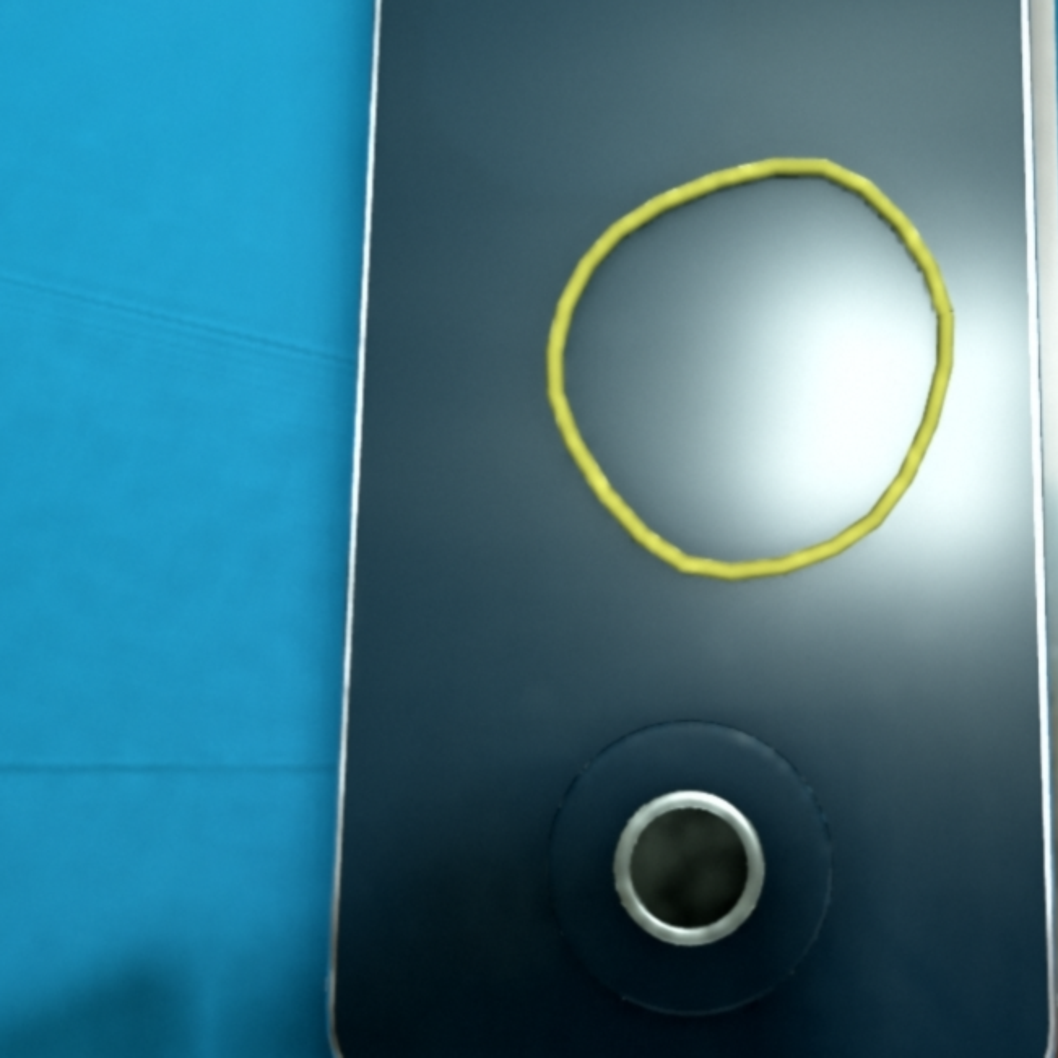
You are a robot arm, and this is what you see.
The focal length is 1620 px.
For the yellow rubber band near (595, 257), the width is 4.5 cm.
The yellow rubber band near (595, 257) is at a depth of 17.9 cm.
